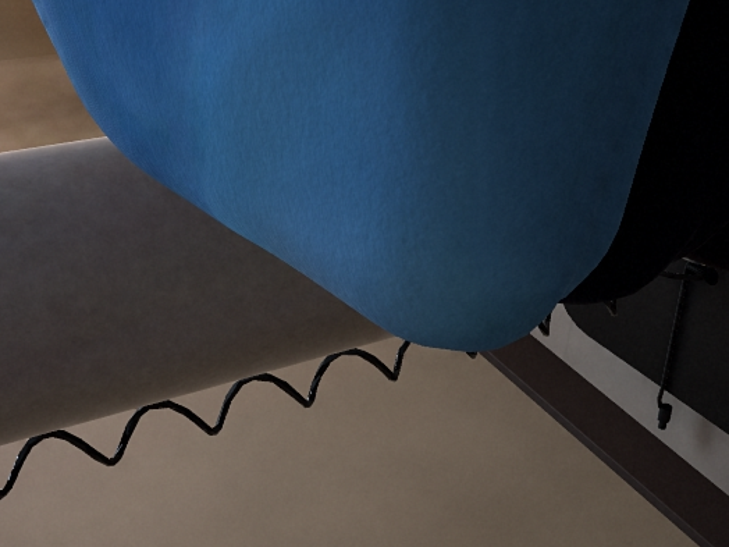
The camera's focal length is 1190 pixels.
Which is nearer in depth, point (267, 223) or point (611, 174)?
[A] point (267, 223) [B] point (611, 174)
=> B
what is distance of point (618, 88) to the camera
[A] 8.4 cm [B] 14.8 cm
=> B
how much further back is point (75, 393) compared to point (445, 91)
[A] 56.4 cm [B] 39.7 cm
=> A
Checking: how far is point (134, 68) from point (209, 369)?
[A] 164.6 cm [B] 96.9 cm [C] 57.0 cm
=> C
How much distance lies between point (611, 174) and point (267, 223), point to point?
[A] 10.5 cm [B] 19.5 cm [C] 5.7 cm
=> C
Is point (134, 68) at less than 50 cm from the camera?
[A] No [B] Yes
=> B
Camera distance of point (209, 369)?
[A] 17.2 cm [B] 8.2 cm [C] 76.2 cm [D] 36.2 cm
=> C
